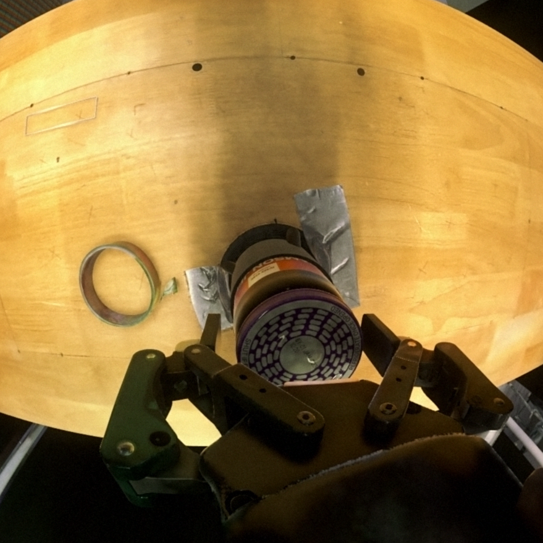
Can you measure the surface at <139, 333> to the thin circular ring at pixel <118, 317> in centimetres? No need to be exact.
=> 3 centimeters
How far from the camera would you say the surface at <299, 211> is?
A) 51 centimeters
B) 25 centimeters
=> B) 25 centimeters
How far back from the lens is the thin circular ring at pixel <118, 317>?
A) 25 centimeters
B) 124 centimeters
C) 72 centimeters
D) 42 centimeters
=> A) 25 centimeters
The surface at <116, 0> is less than 12 centimeters from camera, true?
A) Yes
B) No
=> B) No
